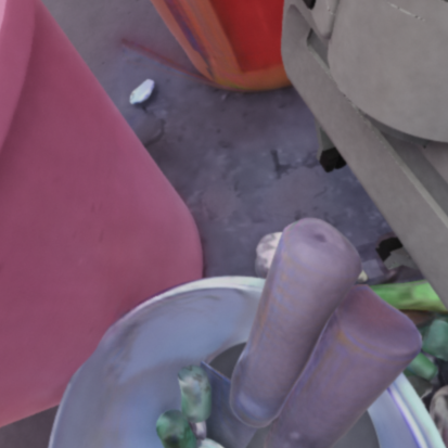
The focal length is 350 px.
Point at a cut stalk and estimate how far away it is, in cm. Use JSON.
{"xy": [200, 383], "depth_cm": 21.6}
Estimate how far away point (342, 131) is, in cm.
19.6
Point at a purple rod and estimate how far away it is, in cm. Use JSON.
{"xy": [307, 270], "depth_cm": 10.5}
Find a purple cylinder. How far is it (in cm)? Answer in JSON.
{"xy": [330, 393], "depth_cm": 12.5}
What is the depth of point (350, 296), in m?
0.120
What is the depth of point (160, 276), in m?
0.234
